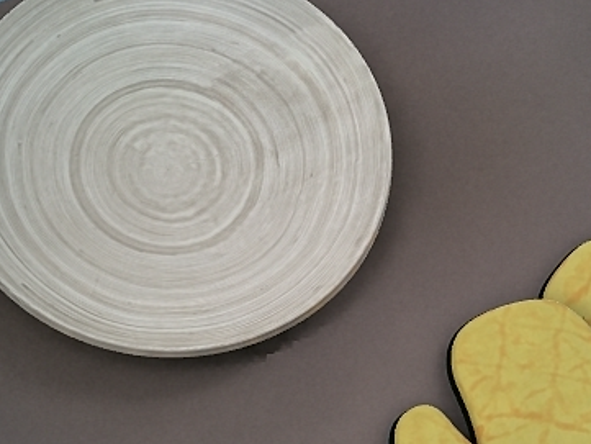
In camera coordinates, the round beige plate at [270, 133] has a depth of 1.84 m.
As the crow flies, the round beige plate at [270, 133] to the spot at [491, 297] is 0.19 m.
Measured point to point, the spot at [311, 5] and the spot at [436, 300] are 0.22 m apart.
The direct distance between the spot at [565, 256] and the spot at [108, 261] works out to 0.31 m.
The spot at [491, 297] appears at a camera distance of 1.81 m.
Measured from the camera, the spot at [565, 256] is 1.82 m away.
